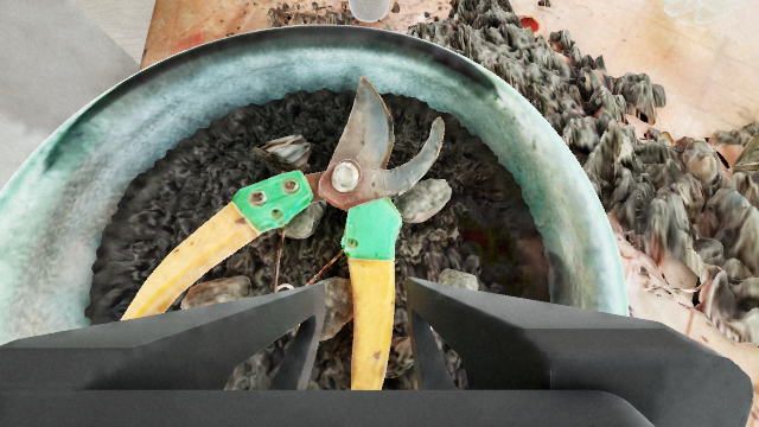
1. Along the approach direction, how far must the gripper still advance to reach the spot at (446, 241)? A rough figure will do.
4 cm.
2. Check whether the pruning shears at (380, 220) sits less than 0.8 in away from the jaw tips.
No
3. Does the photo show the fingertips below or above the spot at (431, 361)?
In the photo, the fingertips are above the spot at (431, 361).
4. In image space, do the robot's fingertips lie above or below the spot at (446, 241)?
The robot's fingertips appear below the spot at (446, 241) in the image.
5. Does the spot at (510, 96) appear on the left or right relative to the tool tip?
Should be right.
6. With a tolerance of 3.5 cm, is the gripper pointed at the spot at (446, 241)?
No
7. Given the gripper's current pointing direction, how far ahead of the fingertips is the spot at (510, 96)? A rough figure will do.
Close to 2 cm.
